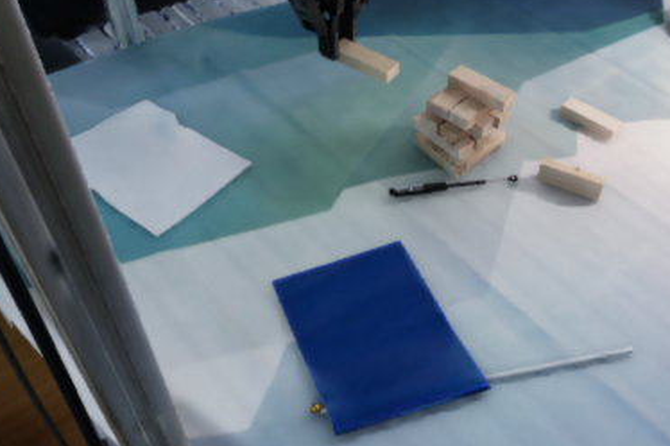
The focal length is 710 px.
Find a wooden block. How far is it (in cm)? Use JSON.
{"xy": [369, 67], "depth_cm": 76.6}
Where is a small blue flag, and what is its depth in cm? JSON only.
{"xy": [380, 307], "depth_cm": 68.1}
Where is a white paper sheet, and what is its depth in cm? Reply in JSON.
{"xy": [129, 169], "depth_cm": 77.9}
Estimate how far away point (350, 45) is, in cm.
78.5
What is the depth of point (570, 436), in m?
0.611
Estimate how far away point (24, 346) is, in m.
1.452
